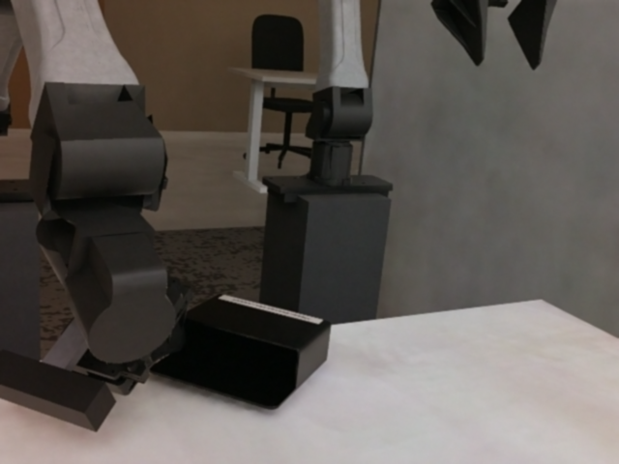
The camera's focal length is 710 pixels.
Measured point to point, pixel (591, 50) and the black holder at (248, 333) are 1.01 metres apart.
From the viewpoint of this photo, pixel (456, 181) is 1.70 metres away.
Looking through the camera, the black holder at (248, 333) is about 0.63 metres away.
